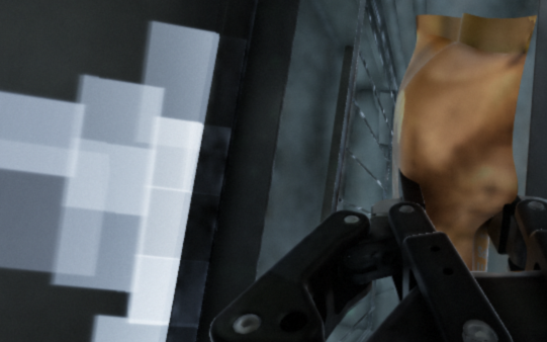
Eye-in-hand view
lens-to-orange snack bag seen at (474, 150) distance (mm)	114
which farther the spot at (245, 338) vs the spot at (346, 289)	spot at (346, 289)
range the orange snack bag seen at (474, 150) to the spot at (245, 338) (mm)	87
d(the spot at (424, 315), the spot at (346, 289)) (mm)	44
